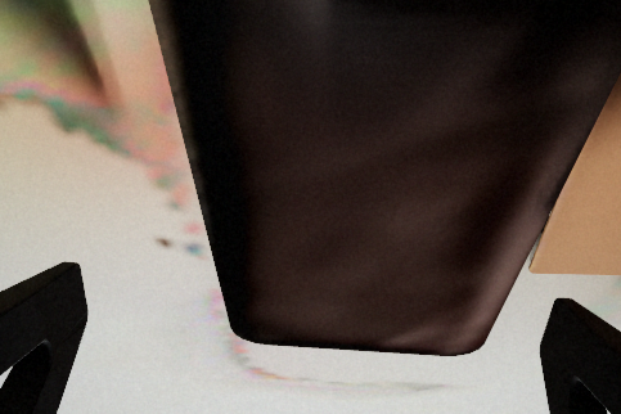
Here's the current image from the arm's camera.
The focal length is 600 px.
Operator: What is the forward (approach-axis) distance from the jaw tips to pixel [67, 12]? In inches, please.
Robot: Approximately 1 inch.
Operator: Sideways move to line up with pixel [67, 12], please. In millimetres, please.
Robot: 48 millimetres to the left, more or less.
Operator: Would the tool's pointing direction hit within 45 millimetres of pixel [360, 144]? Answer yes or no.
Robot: Yes.
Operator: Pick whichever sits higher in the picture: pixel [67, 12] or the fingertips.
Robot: In the picture, pixel [67, 12] appears higher than the fingertips.
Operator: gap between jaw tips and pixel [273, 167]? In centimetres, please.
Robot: approx 3 centimetres
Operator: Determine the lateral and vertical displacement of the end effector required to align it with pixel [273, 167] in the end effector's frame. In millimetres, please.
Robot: Shift 9 millimetres to the left and 21 millimetres up.
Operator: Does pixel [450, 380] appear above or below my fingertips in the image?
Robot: In the image, pixel [450, 380] is below the fingertips.
